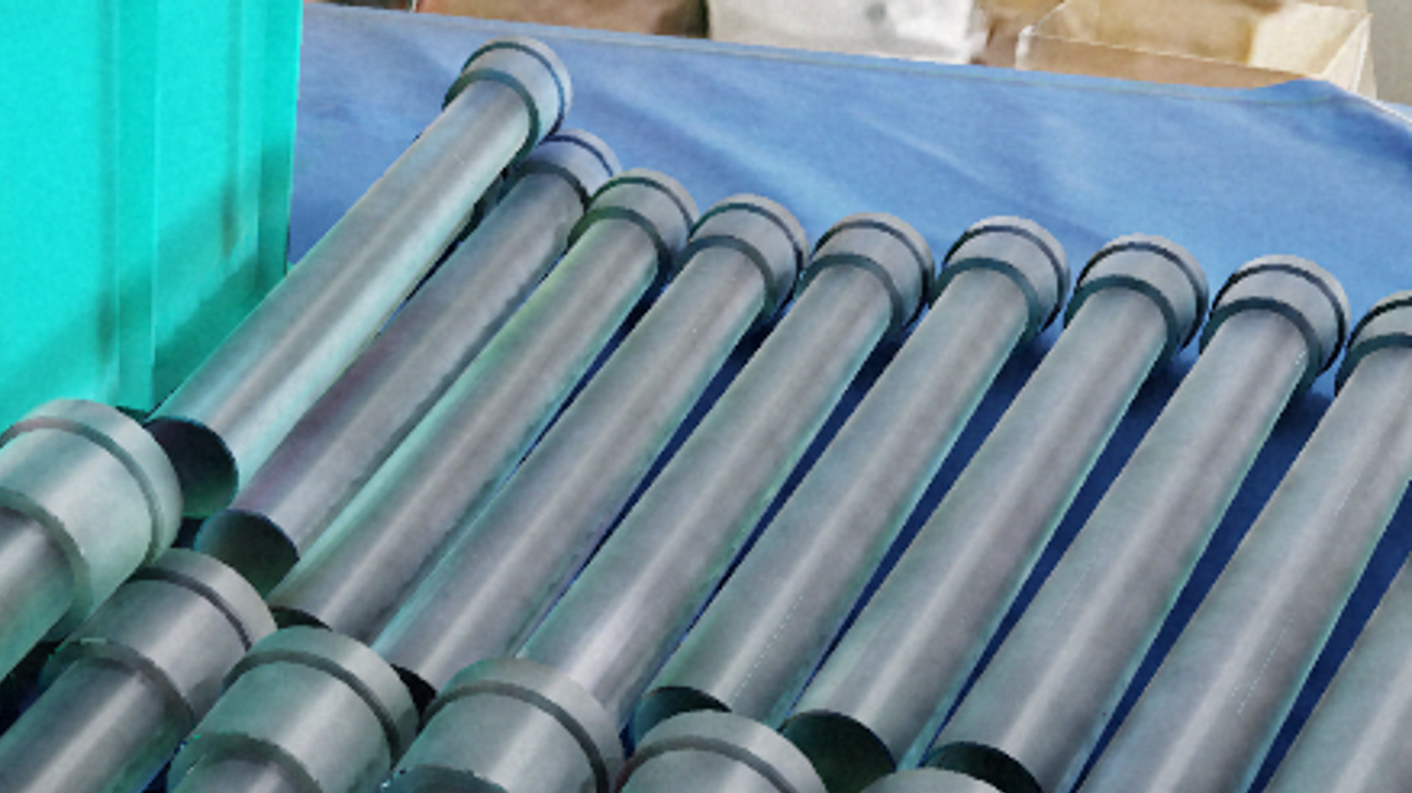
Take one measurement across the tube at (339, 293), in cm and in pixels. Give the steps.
Physical span: about 2.3 cm
Edges: (303, 258), (373, 326)
Span in pixels = sqrt((373 - 303)^2 + (326 - 258)^2) = 98 px
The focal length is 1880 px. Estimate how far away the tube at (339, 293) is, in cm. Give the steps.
Distance from the camera = focal length * physical span / span in pixels = 1880 * 2.3 / 98 = 44.1 cm
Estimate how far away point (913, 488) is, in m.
0.411
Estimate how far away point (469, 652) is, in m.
0.340
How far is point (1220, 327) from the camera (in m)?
0.495
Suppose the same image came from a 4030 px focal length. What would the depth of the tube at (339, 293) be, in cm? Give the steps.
Distance from the camera = focal length * physical span / span in pixels = 4030 * 2.3 / 98 = 94.6 cm
